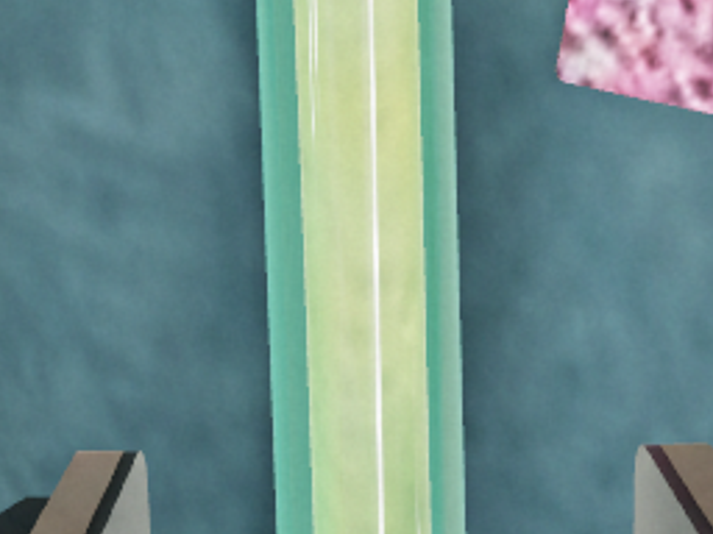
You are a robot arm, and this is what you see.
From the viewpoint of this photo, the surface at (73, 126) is 21.5 cm away.
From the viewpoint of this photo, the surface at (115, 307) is 22.1 cm away.
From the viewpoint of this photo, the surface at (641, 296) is 22.3 cm away.
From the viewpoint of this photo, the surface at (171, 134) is 21.6 cm away.
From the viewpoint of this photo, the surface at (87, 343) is 22.2 cm away.
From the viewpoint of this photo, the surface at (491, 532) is 23.0 cm away.
